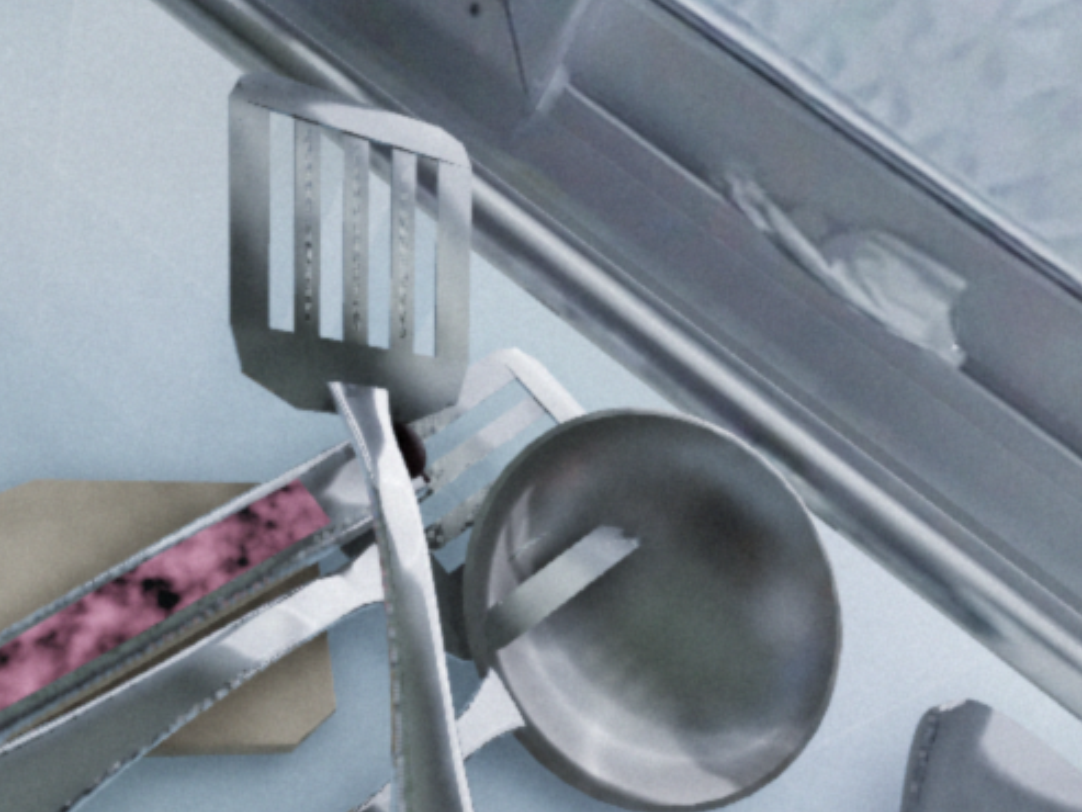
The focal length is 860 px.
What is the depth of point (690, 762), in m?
0.230
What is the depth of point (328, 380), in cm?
22.3
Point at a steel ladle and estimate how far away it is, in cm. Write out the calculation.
Pixel: (641, 714)
Edges: (644, 811), (661, 408)
Apparent size = sqrt((661 - 644)^2 + (811 - 408)^2) = 403 px
Physical size: about 10.7 cm
Distance = focal length * physical size / apparent size = 860 * 10.7 / 403 = 22.8 cm
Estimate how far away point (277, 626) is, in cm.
19.0
